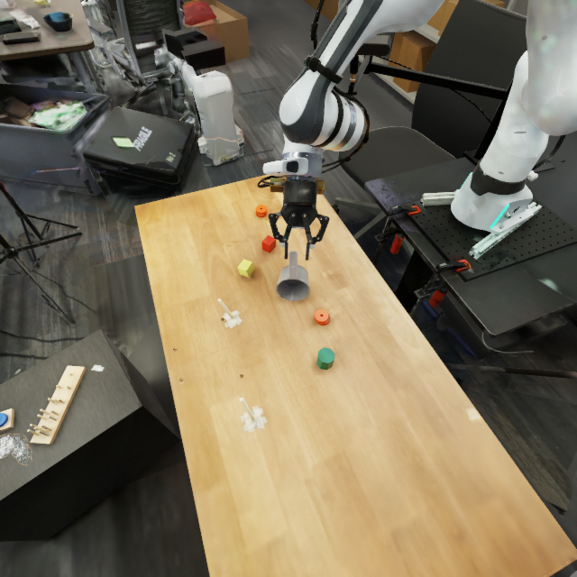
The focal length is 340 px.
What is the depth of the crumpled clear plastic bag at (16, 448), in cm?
85.0
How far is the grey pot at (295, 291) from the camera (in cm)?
84.4
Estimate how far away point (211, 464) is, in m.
0.661
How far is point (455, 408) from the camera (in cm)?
73.0
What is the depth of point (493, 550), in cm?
58.9
